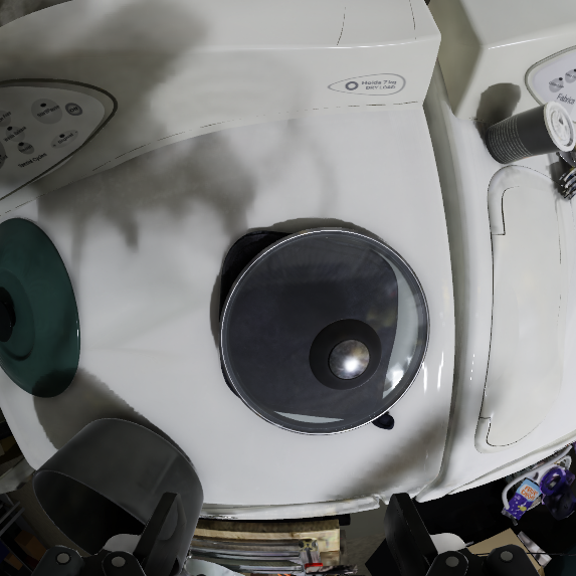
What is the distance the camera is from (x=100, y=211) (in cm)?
25.7

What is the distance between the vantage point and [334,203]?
0.250m

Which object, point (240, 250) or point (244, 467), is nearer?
point (240, 250)

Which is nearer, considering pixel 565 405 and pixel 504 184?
pixel 504 184

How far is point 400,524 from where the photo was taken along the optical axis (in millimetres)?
80

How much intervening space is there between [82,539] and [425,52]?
2.038 feet

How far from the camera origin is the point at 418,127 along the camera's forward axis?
23.2cm

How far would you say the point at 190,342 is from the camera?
27.4cm

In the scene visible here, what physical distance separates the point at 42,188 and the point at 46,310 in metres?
0.139

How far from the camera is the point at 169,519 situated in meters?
0.081

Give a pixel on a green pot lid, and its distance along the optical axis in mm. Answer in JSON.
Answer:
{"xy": [39, 299], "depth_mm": 254}

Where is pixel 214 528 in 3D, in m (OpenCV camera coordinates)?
(-0.157, 0.522, 0.486)

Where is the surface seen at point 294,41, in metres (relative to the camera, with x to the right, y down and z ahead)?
(0.005, -0.172, 0.159)

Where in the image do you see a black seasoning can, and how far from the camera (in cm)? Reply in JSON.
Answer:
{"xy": [504, 137], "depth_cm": 19.2}

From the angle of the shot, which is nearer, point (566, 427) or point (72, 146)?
point (72, 146)

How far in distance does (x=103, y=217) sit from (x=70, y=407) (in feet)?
0.830

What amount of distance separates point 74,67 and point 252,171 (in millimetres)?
176

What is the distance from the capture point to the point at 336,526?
476 millimetres

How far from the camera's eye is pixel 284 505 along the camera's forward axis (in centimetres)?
32.9

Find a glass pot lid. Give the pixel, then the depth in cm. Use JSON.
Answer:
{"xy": [343, 313], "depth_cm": 22.4}
